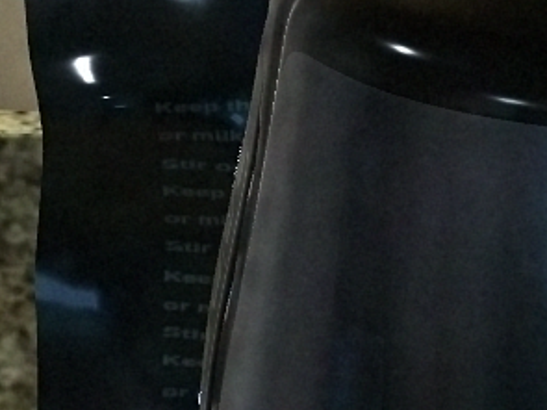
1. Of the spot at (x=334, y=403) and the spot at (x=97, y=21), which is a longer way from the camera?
spot at (x=97, y=21)
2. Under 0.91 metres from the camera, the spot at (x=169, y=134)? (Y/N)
N
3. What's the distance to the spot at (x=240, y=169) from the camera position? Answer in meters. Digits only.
1.046
